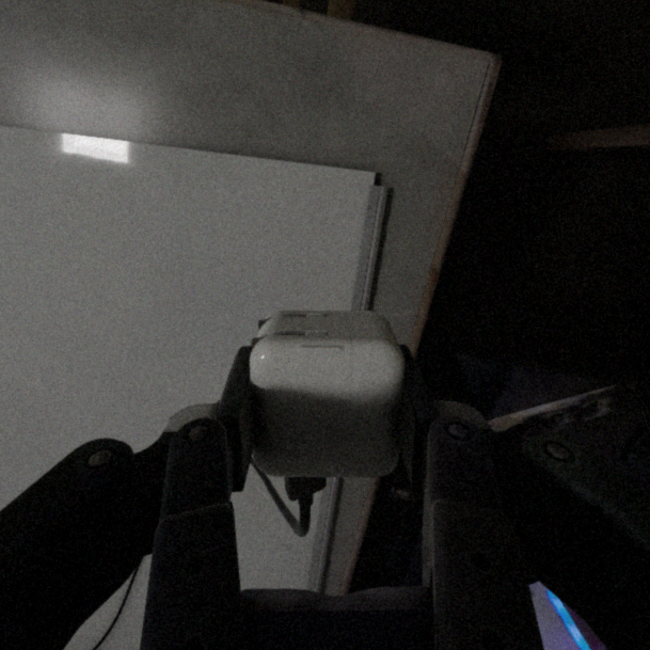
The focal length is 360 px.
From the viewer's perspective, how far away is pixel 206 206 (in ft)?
1.156

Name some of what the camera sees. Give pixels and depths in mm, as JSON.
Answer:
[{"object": "white charger", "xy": [331, 424], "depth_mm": 113}]

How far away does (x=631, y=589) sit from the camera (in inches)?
3.23

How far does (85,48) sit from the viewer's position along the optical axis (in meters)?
0.284

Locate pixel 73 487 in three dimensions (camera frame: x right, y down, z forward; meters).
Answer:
(-0.047, 0.027, 0.075)

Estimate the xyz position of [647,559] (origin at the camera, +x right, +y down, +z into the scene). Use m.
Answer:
(0.050, 0.033, 0.069)

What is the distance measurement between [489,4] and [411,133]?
951mm

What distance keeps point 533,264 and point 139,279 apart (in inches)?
47.49

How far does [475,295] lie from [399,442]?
1220 mm

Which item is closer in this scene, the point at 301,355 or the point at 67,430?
the point at 301,355

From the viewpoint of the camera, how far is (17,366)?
43.6 cm

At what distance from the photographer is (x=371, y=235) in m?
0.365

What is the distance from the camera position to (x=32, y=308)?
404 millimetres

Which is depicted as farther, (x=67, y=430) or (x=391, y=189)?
(x=67, y=430)

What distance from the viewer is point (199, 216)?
1.171 ft

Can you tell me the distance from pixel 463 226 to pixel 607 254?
1.607 ft

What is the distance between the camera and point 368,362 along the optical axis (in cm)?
10.4

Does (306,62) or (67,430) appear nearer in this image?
(306,62)
